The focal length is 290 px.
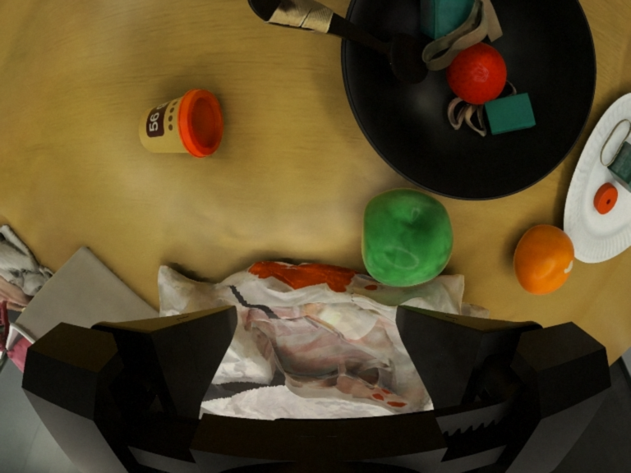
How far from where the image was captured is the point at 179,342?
0.09 m

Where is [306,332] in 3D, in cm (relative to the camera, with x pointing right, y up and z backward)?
(-1.3, -12.7, -37.5)

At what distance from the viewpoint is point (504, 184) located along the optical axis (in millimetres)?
173

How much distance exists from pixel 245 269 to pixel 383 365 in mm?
227

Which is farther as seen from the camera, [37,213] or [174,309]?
[37,213]

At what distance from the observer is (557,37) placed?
11.8 centimetres

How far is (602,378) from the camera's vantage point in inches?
1.90

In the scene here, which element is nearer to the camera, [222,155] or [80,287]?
[222,155]

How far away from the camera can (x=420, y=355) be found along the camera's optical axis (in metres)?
0.12

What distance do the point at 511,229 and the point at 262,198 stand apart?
10.12 inches

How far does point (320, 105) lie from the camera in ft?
0.68

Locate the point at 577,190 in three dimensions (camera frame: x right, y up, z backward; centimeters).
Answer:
(26.3, 4.6, -20.8)

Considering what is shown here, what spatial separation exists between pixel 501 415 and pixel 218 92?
0.25 m

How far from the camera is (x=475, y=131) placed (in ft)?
0.64

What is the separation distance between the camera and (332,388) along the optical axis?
334mm

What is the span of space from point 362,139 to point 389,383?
33.1cm

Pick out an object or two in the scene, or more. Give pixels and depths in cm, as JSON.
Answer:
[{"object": "play dough tub", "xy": [160, 130], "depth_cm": 18.0}, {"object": "small orange toy", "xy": [608, 198], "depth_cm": 20.6}, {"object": "green toy fruit", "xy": [405, 249], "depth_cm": 19.2}, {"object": "red toy", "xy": [478, 84], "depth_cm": 14.6}, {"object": "orange toy fruit", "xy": [541, 260], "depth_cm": 22.4}, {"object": "spoon", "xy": [398, 55], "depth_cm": 16.1}]

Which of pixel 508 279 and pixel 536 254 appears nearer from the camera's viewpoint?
pixel 536 254
